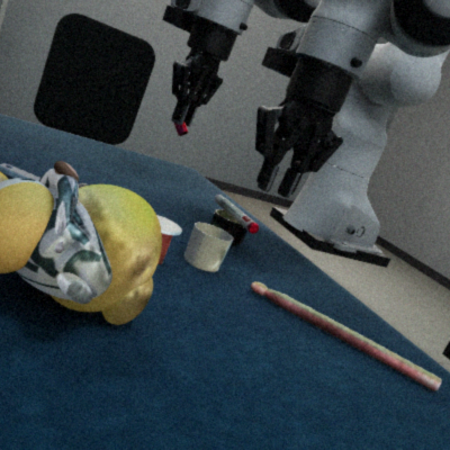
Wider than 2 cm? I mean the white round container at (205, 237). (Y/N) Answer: Y
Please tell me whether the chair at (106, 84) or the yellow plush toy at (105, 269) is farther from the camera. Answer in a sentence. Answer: The chair is farther.
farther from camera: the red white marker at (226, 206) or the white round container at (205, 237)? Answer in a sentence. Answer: The red white marker lies farther out.
